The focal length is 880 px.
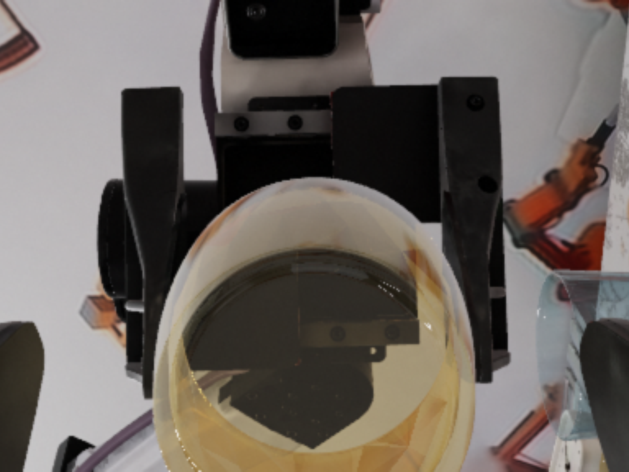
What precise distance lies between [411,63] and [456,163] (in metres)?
0.533

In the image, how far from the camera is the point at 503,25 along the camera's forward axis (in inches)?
31.18

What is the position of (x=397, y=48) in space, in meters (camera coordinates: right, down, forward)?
(0.076, -0.172, 0.800)

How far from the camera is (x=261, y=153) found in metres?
0.337

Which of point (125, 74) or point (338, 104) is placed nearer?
point (338, 104)

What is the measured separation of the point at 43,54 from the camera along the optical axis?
0.802 m

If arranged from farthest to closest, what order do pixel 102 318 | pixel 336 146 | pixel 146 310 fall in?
pixel 102 318
pixel 336 146
pixel 146 310

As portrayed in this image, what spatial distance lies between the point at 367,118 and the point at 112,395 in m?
0.709

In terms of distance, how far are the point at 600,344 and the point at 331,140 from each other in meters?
0.193

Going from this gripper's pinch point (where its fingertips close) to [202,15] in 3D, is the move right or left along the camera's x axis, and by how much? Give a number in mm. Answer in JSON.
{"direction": "left", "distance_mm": 101}

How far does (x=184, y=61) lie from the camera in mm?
805

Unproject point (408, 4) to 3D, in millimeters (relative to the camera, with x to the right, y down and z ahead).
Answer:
(85, -208, 784)

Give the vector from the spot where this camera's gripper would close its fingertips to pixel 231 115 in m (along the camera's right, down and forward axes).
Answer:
(-0.031, -0.057, 0.179)

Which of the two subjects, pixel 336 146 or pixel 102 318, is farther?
pixel 102 318

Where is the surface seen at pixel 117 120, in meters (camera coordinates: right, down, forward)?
(-0.186, -0.109, 0.827)

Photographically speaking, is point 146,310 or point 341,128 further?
point 341,128

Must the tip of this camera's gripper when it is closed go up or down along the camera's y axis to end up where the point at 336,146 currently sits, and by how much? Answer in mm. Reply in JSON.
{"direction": "up", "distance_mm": 45}

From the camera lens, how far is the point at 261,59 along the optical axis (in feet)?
1.102

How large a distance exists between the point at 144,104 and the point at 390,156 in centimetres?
8.9

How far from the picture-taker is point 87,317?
91.1 centimetres

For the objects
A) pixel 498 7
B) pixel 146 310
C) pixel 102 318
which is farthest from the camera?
pixel 102 318

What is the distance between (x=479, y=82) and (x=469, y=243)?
0.071m

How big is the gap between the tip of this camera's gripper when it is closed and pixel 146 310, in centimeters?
11.2

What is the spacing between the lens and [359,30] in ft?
1.143

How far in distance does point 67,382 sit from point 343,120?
71.1 centimetres

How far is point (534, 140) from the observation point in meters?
0.835

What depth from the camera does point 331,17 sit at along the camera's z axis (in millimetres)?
323
